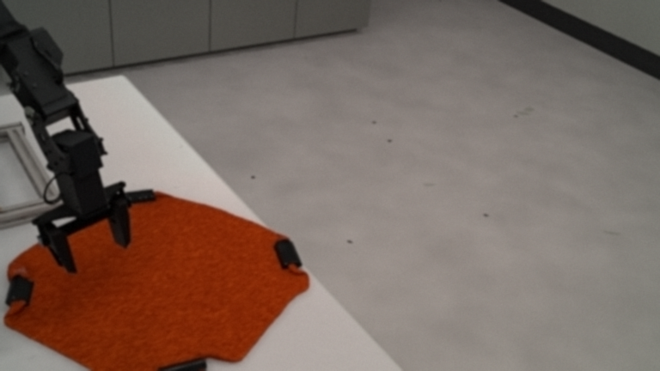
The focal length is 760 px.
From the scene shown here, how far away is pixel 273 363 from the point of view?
31.19 inches

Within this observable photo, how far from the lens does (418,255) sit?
217.1 centimetres

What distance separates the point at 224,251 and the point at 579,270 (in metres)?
1.518

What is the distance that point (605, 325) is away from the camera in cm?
199.6

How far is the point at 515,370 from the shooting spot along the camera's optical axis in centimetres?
183.0

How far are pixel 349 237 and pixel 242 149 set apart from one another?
0.571 metres

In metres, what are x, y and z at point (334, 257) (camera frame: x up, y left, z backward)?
(-0.201, -0.013, -2.127)

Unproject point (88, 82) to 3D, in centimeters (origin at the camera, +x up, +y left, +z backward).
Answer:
(17.3, 40.7, -127.7)

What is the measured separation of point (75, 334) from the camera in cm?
79.5

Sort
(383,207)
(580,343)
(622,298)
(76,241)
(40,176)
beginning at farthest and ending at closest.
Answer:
1. (383,207)
2. (622,298)
3. (580,343)
4. (40,176)
5. (76,241)

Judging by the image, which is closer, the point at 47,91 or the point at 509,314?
the point at 47,91

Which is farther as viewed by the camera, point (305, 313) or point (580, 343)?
point (580, 343)

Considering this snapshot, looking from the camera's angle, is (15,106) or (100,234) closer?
(100,234)

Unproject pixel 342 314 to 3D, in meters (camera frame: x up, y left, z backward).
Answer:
(-0.147, -0.014, -0.864)

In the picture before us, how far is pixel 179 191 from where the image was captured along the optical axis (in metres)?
1.038

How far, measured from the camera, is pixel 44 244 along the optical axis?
74.6 centimetres

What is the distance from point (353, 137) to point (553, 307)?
977 mm

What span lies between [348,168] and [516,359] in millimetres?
912

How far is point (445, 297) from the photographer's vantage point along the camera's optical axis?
202.9 cm

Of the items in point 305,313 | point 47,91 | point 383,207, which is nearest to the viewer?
point 47,91

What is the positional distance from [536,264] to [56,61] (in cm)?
173.2

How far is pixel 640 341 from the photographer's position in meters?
1.960

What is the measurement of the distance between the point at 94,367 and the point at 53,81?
28.5cm
